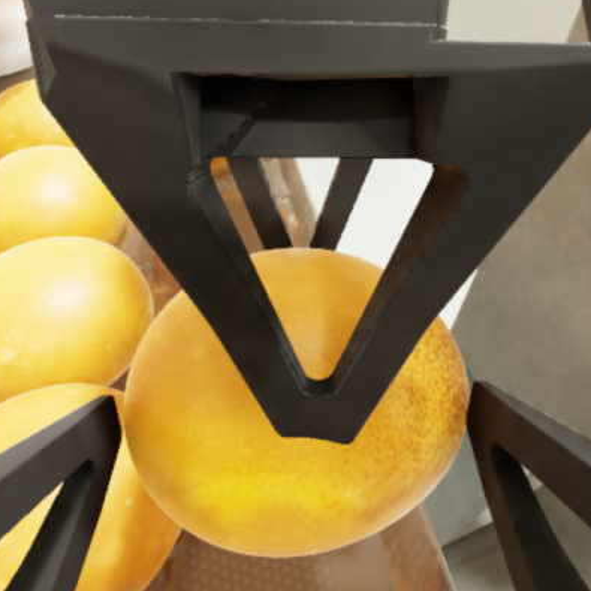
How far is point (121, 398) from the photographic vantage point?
200 mm

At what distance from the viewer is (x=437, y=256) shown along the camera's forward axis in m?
0.063

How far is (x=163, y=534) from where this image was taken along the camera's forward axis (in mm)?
177

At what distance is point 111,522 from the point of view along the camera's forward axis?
163 mm

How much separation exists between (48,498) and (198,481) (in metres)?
0.097

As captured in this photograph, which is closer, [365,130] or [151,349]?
[365,130]

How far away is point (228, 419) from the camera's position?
0.092 metres

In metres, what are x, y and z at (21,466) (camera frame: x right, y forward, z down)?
(-0.045, 0.077, 0.028)

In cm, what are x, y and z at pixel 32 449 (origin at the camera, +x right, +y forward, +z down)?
(-4.7, 8.2, 2.7)

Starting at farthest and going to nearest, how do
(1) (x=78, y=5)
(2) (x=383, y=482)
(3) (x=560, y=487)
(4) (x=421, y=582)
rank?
(4) (x=421, y=582)
(2) (x=383, y=482)
(3) (x=560, y=487)
(1) (x=78, y=5)

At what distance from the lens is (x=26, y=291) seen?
0.217 metres

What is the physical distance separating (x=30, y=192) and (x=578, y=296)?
1.174 feet

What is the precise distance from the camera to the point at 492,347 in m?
0.398

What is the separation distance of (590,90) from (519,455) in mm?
69

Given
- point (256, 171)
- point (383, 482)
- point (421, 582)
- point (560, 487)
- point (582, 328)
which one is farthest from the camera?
point (582, 328)

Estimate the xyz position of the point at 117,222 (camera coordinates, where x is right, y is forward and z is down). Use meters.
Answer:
(-0.122, 0.306, -0.051)

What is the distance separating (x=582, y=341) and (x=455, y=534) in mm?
487

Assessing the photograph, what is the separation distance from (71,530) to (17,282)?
0.163 metres

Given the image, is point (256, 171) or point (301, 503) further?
point (256, 171)

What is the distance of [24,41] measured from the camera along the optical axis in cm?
38.6

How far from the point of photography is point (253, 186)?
0.157 meters

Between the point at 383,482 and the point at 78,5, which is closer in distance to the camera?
the point at 78,5

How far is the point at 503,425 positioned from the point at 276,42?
0.086 meters
